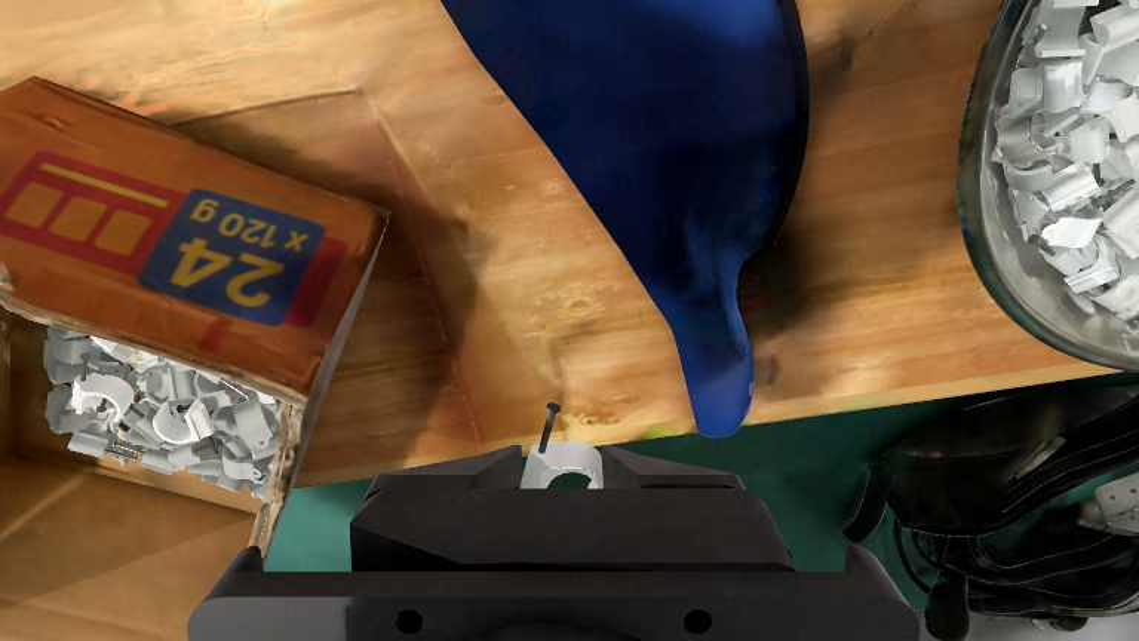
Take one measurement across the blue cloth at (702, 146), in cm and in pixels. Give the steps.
Actual size: about 9.7 cm
Edge pixels: (594, 212), (809, 83)
Size in pixels = sqrt((809 - 594)^2 + (212 - 83)^2) = 251 px
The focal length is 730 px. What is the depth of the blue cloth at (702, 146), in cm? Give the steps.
Distance from the camera = focal length * actual size / size in pixels = 730 * 9.7 / 251 = 28.2 cm
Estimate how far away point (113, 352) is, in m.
0.320
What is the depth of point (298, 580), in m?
0.103
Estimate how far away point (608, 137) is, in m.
0.286
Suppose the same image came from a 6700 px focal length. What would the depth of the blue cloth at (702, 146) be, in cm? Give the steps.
Distance from the camera = focal length * actual size / size in pixels = 6700 * 9.7 / 251 = 258.9 cm
